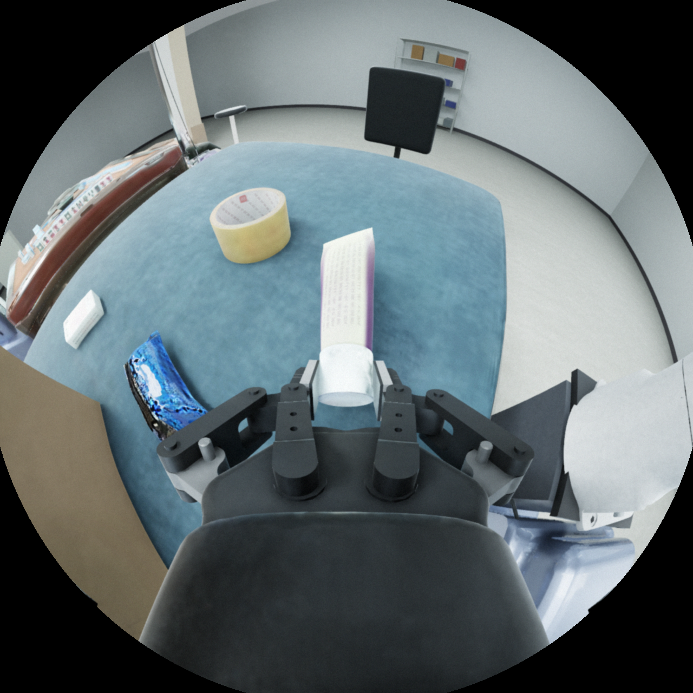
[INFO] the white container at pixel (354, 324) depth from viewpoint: 153 mm.
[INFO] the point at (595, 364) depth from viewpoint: 1059 mm.
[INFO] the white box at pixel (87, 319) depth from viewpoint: 203 mm.
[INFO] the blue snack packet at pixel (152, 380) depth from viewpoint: 160 mm.
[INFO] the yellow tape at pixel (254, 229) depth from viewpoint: 223 mm.
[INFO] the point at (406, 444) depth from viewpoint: 66 mm.
